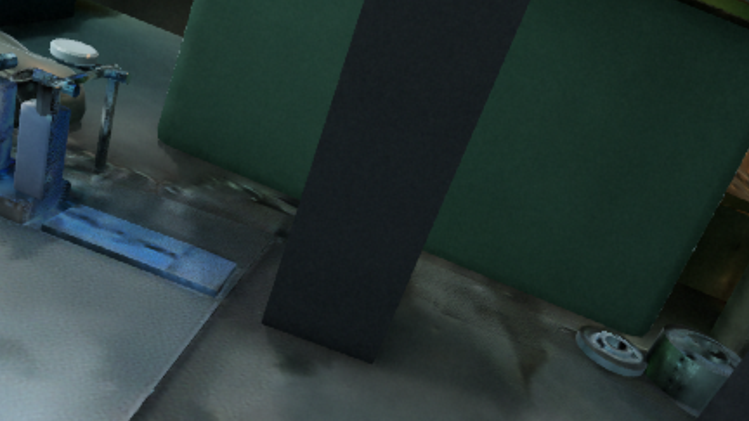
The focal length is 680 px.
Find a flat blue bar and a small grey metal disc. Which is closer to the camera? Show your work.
Flat blue bar: pixel (97, 231), depth ~ 82.9 cm
Small grey metal disc: pixel (604, 338), depth ~ 104.2 cm
Compare the depths: 82.9 < 104.2
Closer: flat blue bar
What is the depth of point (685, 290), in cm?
142.9
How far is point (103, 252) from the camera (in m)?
0.807
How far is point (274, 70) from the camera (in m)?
1.057
